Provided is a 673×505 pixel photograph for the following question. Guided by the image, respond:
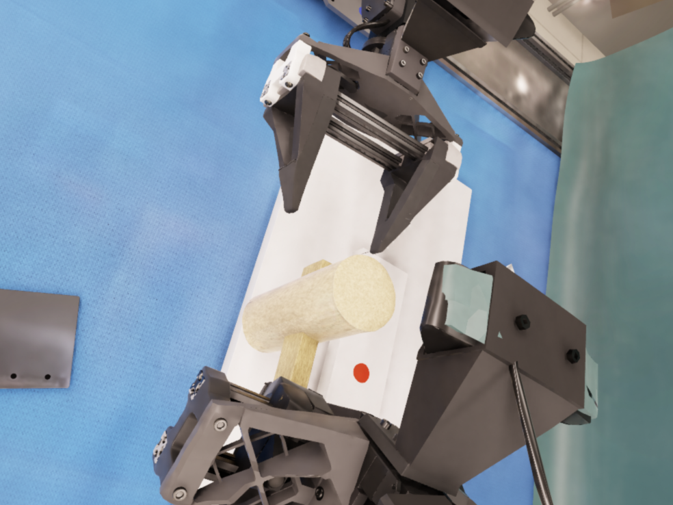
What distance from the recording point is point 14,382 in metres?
0.351

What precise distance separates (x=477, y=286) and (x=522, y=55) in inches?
28.68

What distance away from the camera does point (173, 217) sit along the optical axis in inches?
17.33

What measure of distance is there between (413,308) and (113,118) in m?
0.319

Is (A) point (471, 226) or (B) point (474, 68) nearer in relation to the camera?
(A) point (471, 226)

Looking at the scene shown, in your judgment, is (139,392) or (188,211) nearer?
(139,392)

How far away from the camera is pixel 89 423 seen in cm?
37.2

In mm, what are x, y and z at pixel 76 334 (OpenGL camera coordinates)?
(-180, -57, -380)

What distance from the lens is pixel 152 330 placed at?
0.410m

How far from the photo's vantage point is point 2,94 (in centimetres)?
38.9

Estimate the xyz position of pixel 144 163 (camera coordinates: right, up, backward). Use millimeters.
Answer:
(-153, 71, -437)

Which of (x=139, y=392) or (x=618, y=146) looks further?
(x=618, y=146)

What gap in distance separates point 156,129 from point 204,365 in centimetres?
19.4

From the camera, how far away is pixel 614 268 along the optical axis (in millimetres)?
672

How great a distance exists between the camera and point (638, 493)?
54.8 centimetres

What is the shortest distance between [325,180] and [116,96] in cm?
19.2

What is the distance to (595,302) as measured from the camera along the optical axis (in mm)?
670
